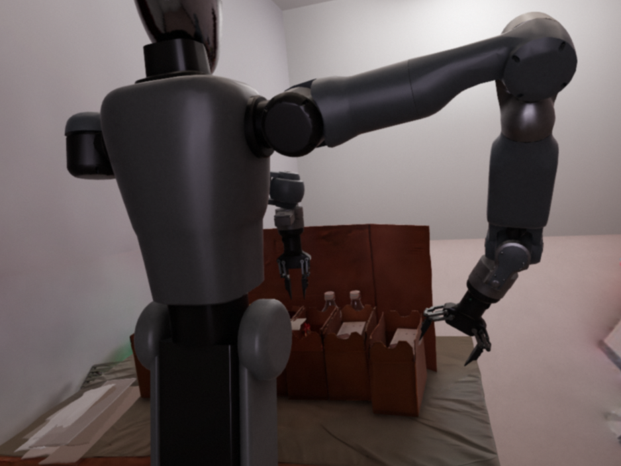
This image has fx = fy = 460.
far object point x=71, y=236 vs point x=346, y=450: Point x=71, y=236.
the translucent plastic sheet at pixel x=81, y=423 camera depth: 123 centimeters.
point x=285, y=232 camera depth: 123 centimeters.
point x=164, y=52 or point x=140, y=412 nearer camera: Point x=164, y=52.
